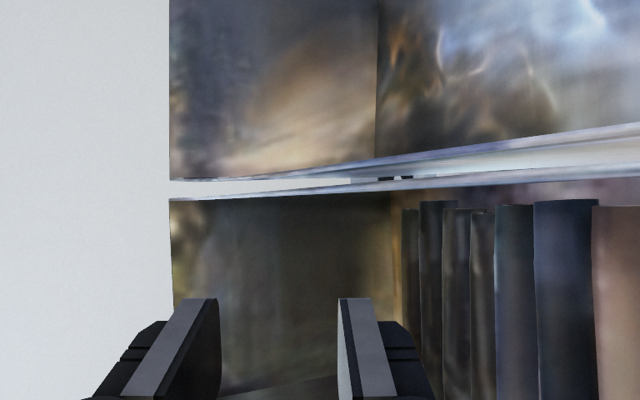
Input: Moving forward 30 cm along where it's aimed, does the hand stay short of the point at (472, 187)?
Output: no
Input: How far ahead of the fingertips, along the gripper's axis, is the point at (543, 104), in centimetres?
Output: Close to 8.9 cm.
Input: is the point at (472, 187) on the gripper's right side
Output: yes
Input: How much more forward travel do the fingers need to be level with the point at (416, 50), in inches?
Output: 7.5 in along the approach axis.
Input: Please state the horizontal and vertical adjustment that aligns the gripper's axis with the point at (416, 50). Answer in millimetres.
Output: Shift 61 mm to the right and 68 mm up.
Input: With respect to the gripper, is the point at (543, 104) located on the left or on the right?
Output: Right!
